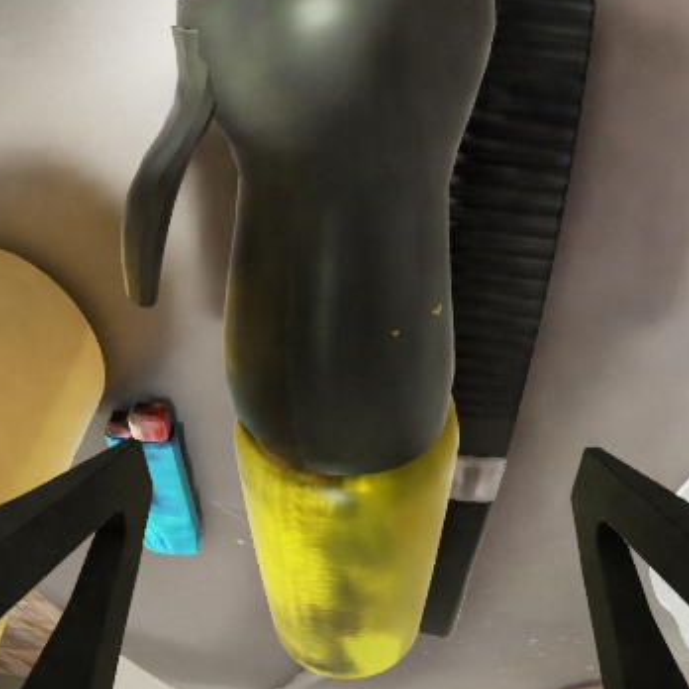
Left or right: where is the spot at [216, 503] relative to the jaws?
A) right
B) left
B

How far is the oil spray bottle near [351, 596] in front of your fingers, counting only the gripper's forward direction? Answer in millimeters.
15 mm

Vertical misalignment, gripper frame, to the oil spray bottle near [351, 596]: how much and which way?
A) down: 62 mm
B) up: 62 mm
A

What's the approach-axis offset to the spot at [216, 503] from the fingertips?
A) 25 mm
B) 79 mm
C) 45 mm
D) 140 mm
B

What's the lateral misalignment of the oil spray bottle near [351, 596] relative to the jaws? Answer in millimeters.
left: 4 mm

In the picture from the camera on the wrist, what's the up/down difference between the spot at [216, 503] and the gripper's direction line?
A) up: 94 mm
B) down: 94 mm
B

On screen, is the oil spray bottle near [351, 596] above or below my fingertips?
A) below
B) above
A

